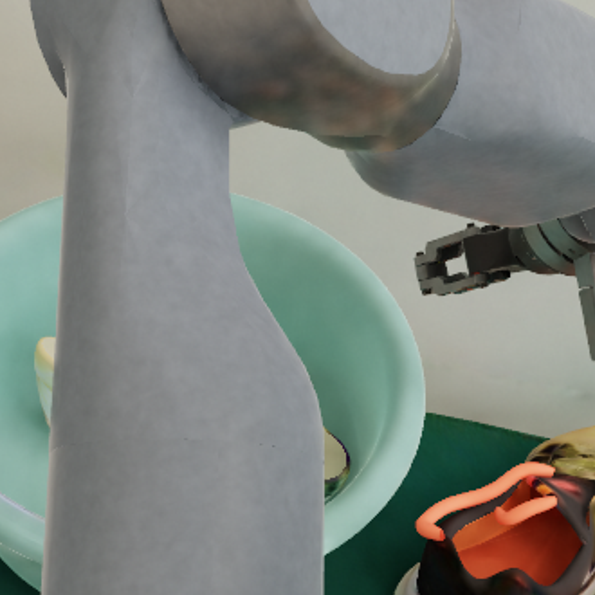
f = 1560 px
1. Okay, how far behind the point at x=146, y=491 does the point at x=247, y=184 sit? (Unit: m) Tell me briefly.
I'd say 0.909 meters.
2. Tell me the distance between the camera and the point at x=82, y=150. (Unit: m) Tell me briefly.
The point at x=82, y=150 sits about 0.492 meters away.
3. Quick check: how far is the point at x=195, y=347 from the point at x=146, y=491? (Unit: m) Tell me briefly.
Around 0.046 meters, point to point.
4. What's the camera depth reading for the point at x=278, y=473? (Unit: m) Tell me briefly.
0.465 meters.
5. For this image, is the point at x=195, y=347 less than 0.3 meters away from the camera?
No
